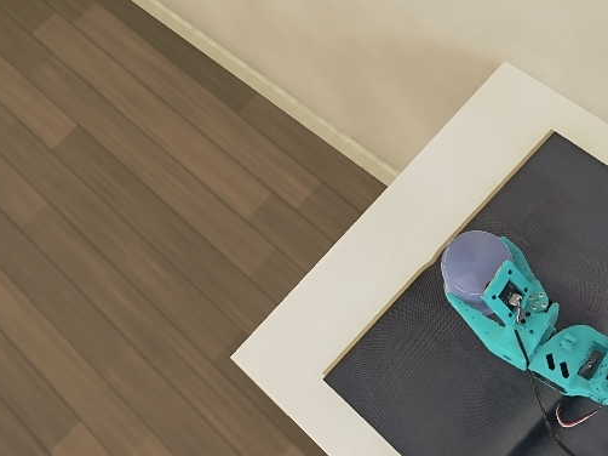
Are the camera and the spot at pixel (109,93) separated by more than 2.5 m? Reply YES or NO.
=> NO.
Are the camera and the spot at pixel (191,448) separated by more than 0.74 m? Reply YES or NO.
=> YES.
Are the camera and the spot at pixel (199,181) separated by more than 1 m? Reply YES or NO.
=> YES.
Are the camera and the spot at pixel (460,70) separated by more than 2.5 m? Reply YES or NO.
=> NO.
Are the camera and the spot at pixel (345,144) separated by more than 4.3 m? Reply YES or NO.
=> NO.
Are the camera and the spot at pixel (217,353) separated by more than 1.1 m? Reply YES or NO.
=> YES.
